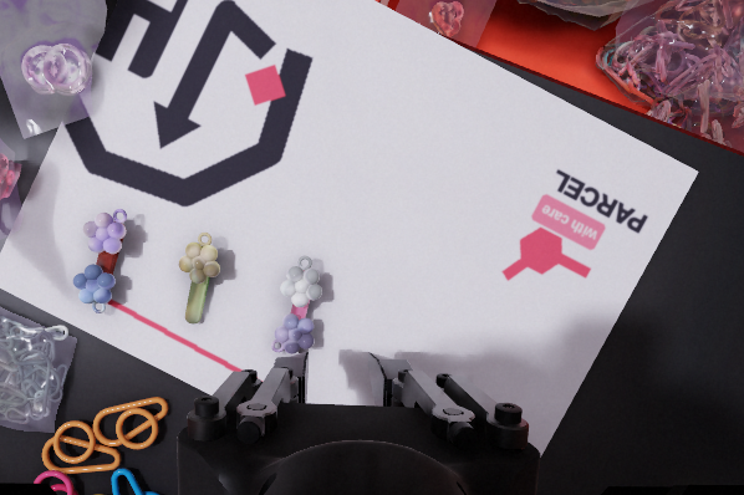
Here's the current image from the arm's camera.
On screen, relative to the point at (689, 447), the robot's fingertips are higher.
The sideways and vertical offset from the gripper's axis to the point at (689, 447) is 20.6 cm to the right and 6.2 cm down.
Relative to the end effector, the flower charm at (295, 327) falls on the left.
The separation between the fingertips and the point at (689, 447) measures 21.9 cm.
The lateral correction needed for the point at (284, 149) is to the left.
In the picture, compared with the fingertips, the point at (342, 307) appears higher.
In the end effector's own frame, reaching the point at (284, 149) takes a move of 3.0 cm to the left, 10.7 cm up and 4.6 cm forward.
